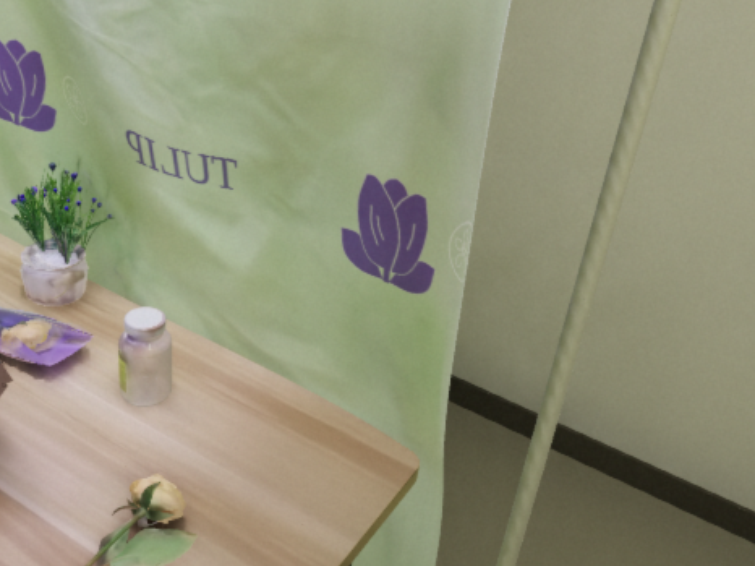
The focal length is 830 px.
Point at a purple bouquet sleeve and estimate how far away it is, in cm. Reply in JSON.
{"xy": [7, 323], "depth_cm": 110.3}
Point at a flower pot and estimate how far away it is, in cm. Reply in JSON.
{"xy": [44, 270], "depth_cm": 117.4}
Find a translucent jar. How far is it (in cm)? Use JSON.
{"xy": [135, 380], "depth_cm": 102.0}
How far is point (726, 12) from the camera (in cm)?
159.1
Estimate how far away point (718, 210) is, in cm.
173.1
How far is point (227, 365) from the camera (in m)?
1.134
